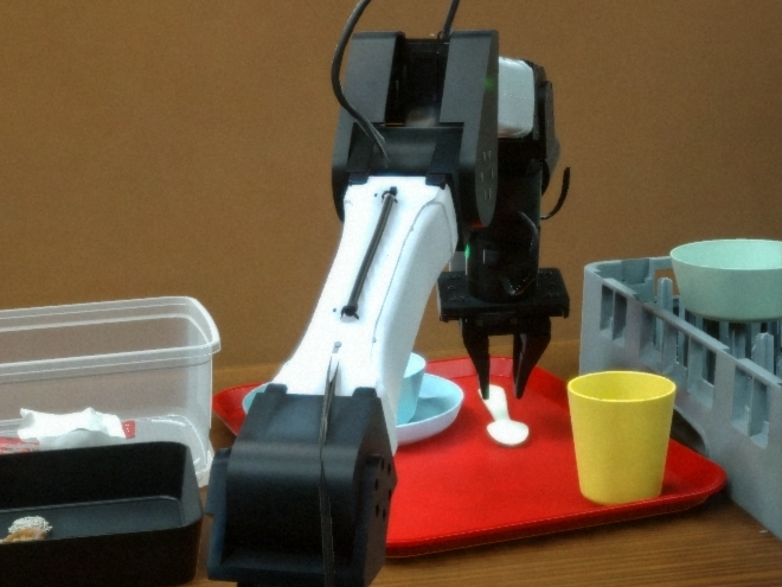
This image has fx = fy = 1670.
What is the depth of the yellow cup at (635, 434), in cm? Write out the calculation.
Real span ≈ 6.7 cm
Edges: (574, 442), (669, 430)
Span in pixels = sqrt((669 - 574)^2 + (442 - 430)^2) = 96 px
Distance = focal length * real span / span in pixels = 1670 * 6.7 / 96 = 116.6 cm
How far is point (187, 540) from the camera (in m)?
1.075
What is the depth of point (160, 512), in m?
1.215
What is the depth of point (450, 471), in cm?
127.9
